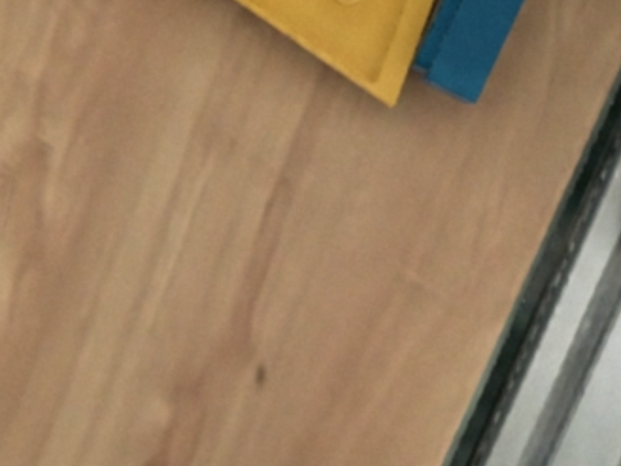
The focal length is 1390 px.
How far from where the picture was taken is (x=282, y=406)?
1.512 ft

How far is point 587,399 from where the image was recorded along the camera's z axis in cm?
46.0

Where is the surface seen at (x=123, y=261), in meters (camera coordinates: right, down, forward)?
(-0.062, 0.009, 0.457)

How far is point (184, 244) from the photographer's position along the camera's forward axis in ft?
1.498

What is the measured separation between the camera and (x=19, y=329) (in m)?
0.458

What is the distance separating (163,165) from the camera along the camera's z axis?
45.4cm

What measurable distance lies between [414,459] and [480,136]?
10.8cm

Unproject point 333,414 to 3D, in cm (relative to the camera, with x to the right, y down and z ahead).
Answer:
(0.7, 6.0, 46.1)

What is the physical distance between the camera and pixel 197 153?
45.4 centimetres

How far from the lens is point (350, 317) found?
0.459m

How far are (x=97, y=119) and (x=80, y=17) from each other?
33 mm

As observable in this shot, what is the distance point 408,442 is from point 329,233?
0.074m

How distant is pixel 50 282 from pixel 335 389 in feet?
0.331

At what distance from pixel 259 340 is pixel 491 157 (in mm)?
96

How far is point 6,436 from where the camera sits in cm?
46.1

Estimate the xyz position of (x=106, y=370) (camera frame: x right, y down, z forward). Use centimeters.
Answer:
(-6.8, 4.6, 45.9)

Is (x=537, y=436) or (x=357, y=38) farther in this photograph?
(x=537, y=436)

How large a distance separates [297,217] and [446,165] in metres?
0.051

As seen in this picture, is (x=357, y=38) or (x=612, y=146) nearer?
(x=357, y=38)

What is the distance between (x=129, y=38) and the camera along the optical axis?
451 millimetres
